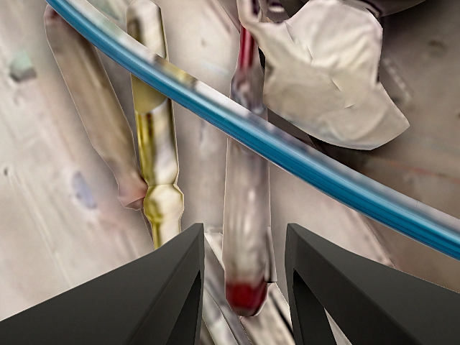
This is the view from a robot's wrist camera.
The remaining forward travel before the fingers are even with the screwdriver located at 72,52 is 2 inches.
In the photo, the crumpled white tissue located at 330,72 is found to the right of the gripper.
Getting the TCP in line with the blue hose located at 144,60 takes 1 inch to the left and 2 inches up.
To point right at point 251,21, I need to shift 0 inches to the right and 2 inches up.
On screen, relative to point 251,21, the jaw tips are lower.
